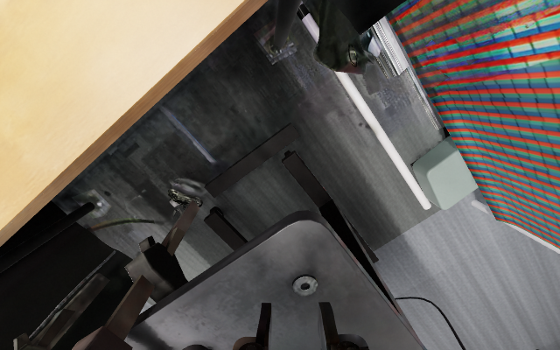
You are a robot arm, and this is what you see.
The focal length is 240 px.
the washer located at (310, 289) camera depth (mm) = 190
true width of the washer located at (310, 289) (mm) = 20
